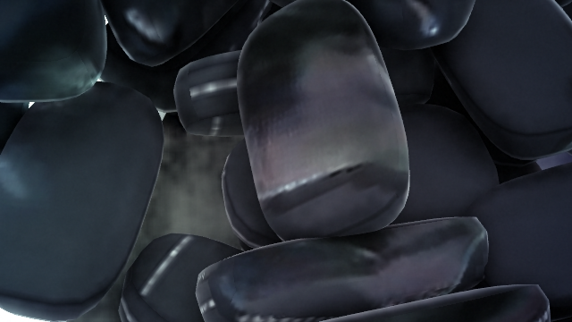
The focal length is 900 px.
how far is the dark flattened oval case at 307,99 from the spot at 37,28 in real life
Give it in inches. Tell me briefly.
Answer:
Roughly 5.3 inches in a straight line.
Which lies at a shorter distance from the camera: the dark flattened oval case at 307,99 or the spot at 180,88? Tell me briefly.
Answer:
The dark flattened oval case at 307,99.
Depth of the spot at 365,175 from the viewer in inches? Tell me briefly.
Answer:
About 15.2 inches.
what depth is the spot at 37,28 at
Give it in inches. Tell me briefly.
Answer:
16.8 inches.
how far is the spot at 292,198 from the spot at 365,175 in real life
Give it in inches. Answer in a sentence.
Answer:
My estimate is 1.5 inches.
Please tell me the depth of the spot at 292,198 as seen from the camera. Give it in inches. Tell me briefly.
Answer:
Estimated at 15.9 inches.
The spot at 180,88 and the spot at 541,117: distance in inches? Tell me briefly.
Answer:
7.3 inches or so.
